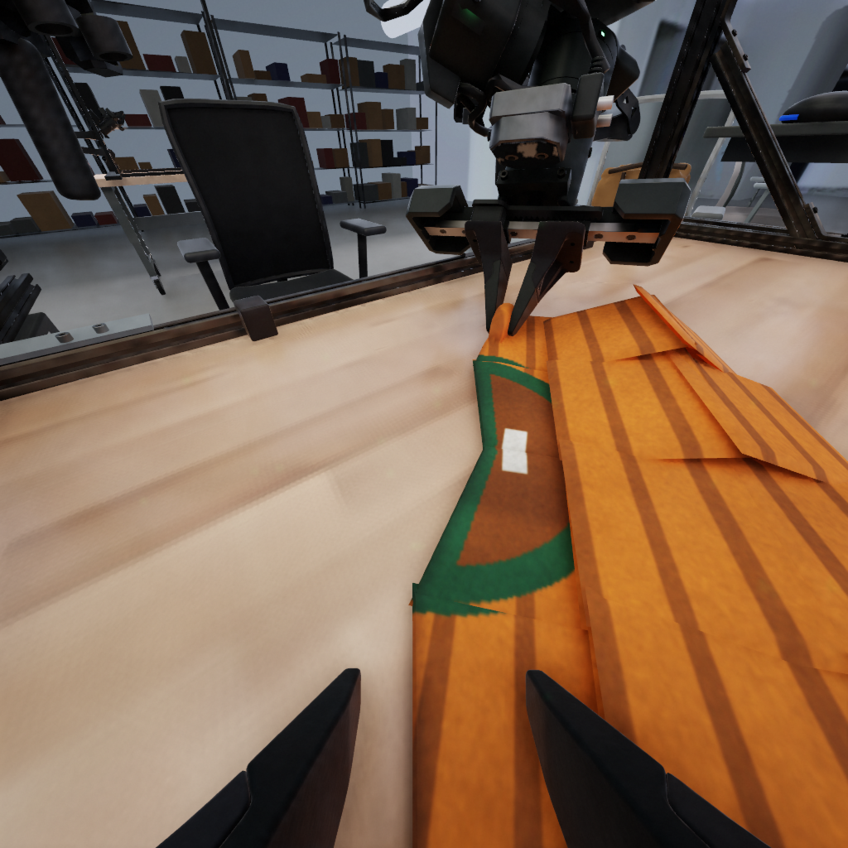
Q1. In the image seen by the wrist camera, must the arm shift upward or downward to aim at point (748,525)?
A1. up

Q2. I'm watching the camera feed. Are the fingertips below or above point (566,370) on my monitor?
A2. below

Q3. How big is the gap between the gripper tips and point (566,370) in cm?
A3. around 17.9 cm

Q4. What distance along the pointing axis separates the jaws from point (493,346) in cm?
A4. around 14.8 cm

